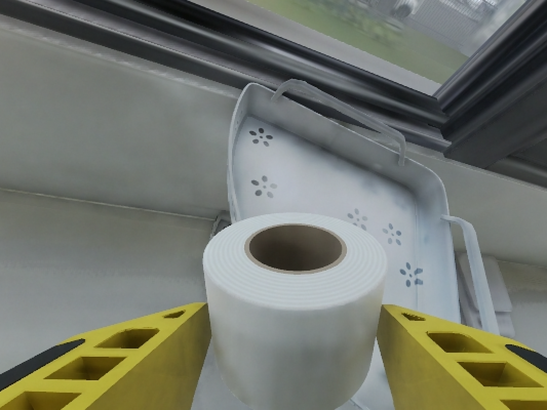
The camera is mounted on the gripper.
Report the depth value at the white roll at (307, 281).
It's 6.7 cm away.
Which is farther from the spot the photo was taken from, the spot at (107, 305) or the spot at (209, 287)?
Farther: the spot at (107, 305)
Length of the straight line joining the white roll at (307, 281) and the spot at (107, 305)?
Best guess: 44.0 cm.
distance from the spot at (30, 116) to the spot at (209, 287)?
That's roughly 34.3 cm.
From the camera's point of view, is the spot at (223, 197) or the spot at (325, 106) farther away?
the spot at (223, 197)
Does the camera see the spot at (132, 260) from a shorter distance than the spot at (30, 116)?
Nope.
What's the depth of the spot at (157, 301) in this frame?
Depth: 41.2 cm.
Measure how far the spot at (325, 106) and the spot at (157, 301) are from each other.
Around 39.5 cm.
